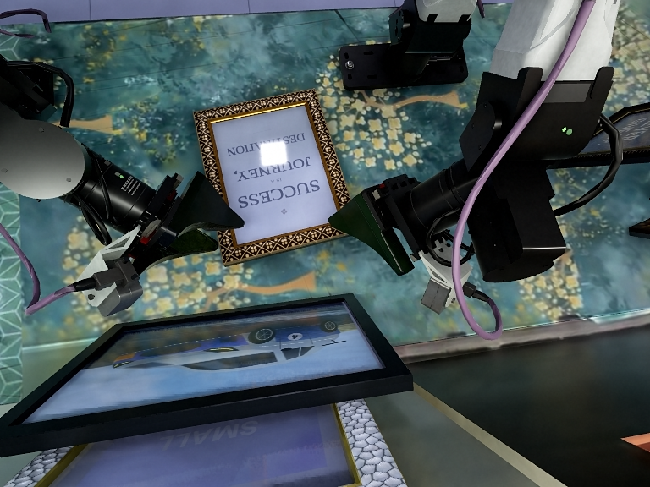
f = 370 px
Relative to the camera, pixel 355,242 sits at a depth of 0.544 m.
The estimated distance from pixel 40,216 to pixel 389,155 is 0.505 m.
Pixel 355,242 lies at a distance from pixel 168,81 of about 0.369 m.
